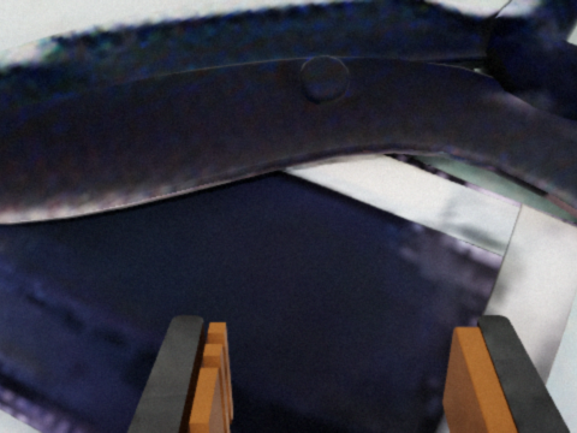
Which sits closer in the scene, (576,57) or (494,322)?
(494,322)

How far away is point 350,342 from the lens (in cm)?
10.9

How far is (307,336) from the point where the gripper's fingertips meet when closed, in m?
0.027

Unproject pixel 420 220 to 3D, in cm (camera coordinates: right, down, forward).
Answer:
(2.4, 0.1, 11.4)

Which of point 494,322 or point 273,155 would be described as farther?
point 273,155

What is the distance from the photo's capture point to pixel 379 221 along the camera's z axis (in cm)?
11.5

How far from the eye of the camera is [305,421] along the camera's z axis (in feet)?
0.346

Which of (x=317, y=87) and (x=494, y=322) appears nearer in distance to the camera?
(x=494, y=322)

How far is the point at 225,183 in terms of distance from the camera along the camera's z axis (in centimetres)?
11.9

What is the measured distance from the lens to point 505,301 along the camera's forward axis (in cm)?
10.9

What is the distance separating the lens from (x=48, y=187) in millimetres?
116

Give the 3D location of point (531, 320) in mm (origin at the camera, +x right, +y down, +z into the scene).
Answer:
(43, 18, 108)

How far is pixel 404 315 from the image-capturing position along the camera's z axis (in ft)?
0.362

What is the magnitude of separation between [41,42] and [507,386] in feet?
0.351

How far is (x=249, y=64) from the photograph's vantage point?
12.0 centimetres

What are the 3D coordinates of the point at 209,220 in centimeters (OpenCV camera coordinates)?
(-1.5, 0.1, 11.7)

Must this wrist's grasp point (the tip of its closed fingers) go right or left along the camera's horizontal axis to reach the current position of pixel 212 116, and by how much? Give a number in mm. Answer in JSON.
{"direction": "left", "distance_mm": 21}

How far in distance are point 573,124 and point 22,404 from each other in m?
0.110

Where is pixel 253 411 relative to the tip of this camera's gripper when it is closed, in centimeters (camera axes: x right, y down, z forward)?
(-1.3, 1.4, 2.4)

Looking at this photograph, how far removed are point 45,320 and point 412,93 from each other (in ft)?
0.258

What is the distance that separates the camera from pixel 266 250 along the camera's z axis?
0.115 m
